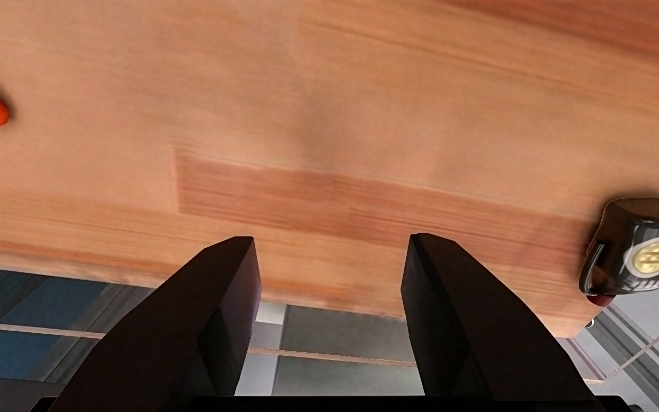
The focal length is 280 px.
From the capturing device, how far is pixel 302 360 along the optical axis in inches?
16.93

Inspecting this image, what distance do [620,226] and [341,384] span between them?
473 millimetres

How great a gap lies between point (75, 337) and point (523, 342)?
0.31m

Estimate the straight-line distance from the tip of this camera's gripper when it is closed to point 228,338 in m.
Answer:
0.03

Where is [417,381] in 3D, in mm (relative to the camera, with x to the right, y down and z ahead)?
(148, 295, 463)

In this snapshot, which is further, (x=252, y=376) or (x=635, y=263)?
(x=252, y=376)

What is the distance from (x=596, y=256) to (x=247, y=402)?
15.0cm

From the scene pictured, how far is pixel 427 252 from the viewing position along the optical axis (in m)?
0.07

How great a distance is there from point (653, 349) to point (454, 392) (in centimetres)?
52.3

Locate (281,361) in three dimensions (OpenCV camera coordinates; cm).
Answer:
(-7.5, 24.3, 43.1)

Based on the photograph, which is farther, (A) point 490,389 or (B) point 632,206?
(B) point 632,206

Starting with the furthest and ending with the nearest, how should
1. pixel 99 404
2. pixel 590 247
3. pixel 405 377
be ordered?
1. pixel 405 377
2. pixel 590 247
3. pixel 99 404

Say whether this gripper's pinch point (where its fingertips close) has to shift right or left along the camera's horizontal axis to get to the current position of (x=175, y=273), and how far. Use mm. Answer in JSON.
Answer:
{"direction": "left", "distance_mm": 35}

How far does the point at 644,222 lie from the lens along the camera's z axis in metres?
0.10

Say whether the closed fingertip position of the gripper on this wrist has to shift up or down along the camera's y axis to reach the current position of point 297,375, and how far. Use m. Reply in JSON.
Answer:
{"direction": "down", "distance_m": 0.258}

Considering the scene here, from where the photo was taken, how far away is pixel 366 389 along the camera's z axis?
47.4 cm

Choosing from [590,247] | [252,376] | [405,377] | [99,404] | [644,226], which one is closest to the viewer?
[99,404]

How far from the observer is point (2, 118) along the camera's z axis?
0.10 meters

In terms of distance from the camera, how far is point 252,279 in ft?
0.25

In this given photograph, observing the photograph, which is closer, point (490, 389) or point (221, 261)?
point (490, 389)

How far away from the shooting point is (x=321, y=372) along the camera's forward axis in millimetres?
447

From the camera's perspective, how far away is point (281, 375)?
1.478 feet

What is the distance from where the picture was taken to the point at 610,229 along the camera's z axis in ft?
0.38

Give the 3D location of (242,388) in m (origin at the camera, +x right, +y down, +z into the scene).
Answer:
(-0.372, 0.781, 1.183)

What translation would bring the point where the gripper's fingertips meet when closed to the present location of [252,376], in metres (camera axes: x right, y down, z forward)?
(-0.321, 0.687, 1.056)

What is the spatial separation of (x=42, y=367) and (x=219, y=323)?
0.838 ft

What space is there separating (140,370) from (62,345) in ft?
0.87
